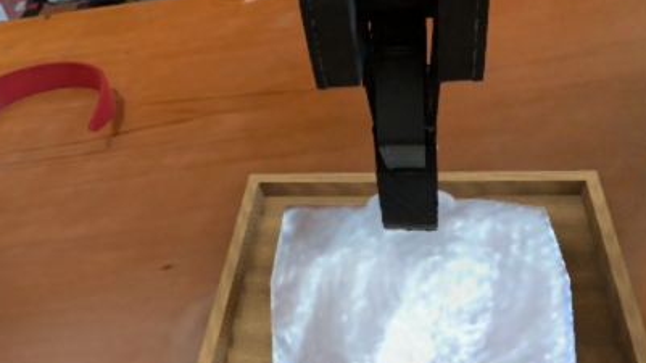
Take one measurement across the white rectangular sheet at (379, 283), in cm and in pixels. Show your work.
Physical size ≈ 15.2 cm
Opposite edges: (270, 283), (569, 283)
Size in the image = 569 - 270 = 299 px
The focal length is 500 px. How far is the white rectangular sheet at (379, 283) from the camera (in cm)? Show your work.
Depth = focal length * physical size / size in the image = 500 * 15.2 / 299 = 25.4 cm
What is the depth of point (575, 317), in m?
0.290
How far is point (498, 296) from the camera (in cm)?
24.8
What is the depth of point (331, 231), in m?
0.276
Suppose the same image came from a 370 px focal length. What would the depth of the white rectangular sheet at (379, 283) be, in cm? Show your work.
Depth = focal length * physical size / size in the image = 370 * 15.2 / 299 = 18.8 cm
